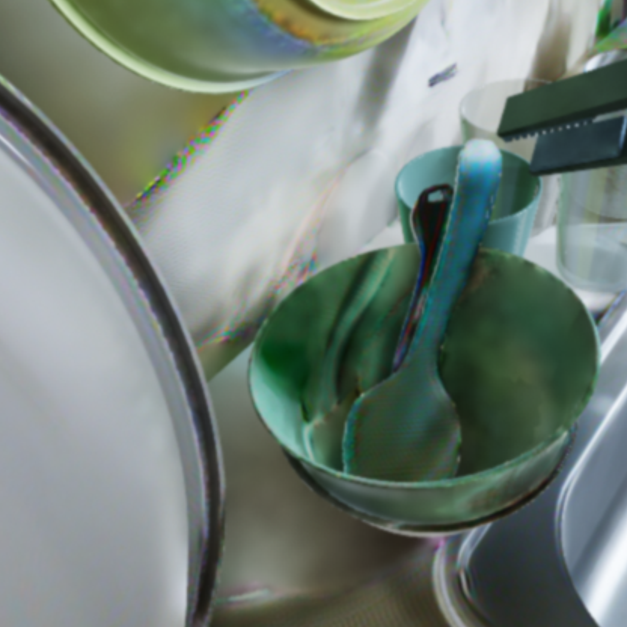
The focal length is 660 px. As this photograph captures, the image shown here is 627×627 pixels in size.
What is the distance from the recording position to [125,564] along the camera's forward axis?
0.159m

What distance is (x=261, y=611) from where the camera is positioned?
32.6 cm

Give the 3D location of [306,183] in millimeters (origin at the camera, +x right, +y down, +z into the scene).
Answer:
(-5, -85, 426)

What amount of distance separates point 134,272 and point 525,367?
20.1 centimetres

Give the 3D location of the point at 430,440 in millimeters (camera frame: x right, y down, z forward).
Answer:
(53, 57, 306)

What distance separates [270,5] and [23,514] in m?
0.155

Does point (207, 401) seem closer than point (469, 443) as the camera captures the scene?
Yes

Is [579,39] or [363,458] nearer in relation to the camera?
[363,458]

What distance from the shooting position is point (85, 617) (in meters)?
0.149

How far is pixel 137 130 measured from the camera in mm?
311

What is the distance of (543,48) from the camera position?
613mm

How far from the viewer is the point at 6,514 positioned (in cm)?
13.5

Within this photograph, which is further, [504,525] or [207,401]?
[504,525]

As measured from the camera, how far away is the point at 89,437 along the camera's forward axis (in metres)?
0.156

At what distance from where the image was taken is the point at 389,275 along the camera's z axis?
362mm

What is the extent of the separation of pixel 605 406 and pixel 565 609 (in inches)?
4.77

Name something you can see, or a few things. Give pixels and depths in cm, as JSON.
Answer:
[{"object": "blue-green spatula", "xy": [376, 440], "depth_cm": 30.9}, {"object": "dark utensil", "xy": [425, 220], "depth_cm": 35.5}]

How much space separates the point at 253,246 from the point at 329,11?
220mm
